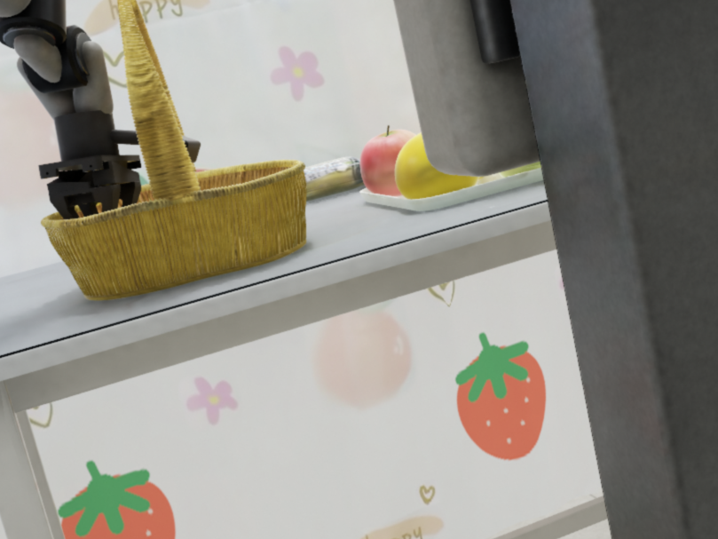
Prompt: What's the distance to pixel (662, 336) from the camera position? Measure in metres. Round it. Digits only.
Response: 0.66

Prompt: distance camera the white tray at (494, 184)
Measure in metres. Round it. Digits only.
Response: 1.12

Prompt: Say which is more distant from the camera: pixel (86, 353) or pixel (98, 78).
Response: pixel (98, 78)

Prompt: Of the yellow wicker basket at (264, 220) and pixel (408, 42), is the latter farther from the camera? Reply YES or NO.
Response: NO

